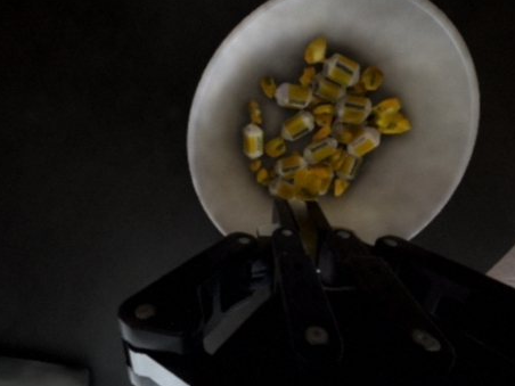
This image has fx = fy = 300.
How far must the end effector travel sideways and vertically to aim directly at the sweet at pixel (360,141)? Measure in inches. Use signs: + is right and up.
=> [+2.2, +1.1]
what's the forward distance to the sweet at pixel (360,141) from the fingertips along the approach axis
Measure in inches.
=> 2.4
